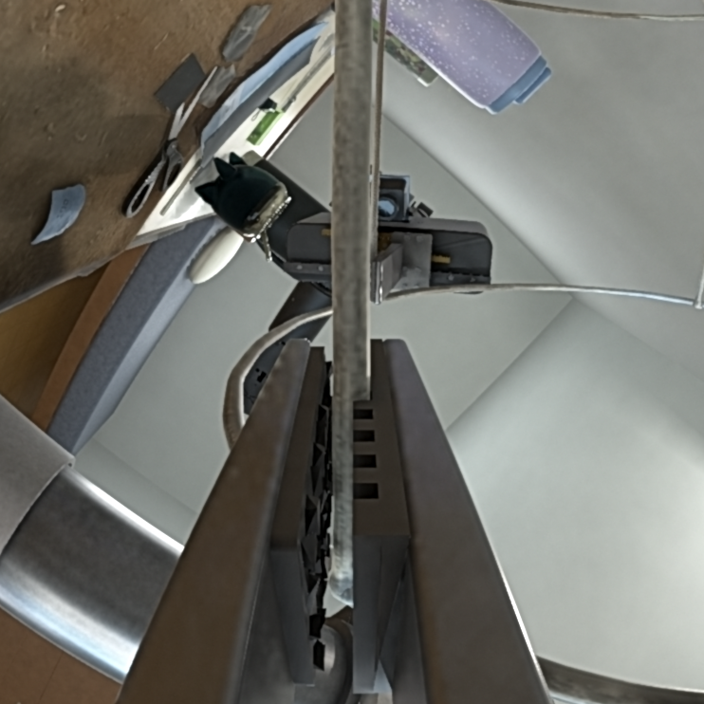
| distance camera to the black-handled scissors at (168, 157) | 429 millimeters. |
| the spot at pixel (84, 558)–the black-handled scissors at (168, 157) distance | 377 millimeters. |
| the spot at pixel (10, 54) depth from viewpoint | 152 millimeters. |
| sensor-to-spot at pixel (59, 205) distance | 290 millimeters. |
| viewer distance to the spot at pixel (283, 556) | 32 millimeters. |
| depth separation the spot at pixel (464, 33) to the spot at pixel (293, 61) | 169 millimeters. |
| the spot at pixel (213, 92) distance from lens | 406 millimeters. |
